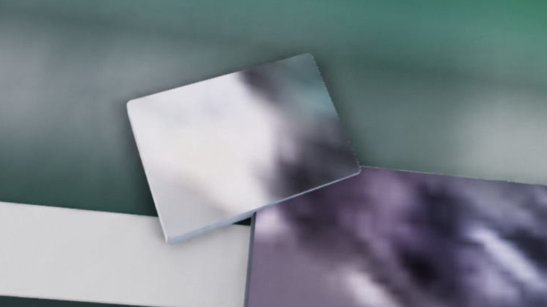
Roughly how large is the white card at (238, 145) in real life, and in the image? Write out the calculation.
True size ≈ 11.8 cm
Edge pixels: (146, 174), (337, 115)
Apparent size = √((337 − 146)² + (174 − 115)²) = 200 px
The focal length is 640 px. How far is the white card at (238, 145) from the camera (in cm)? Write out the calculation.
Distance from the camera = focal length × true size / apparent size = 640 × 11.8 / 200 = 37.8 cm
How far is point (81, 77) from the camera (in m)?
0.393
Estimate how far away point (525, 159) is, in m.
0.434
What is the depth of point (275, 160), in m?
0.374
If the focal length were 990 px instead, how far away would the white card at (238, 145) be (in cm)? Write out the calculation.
Distance from the camera = focal length × true size / apparent size = 990 × 11.8 / 200 = 58.4 cm
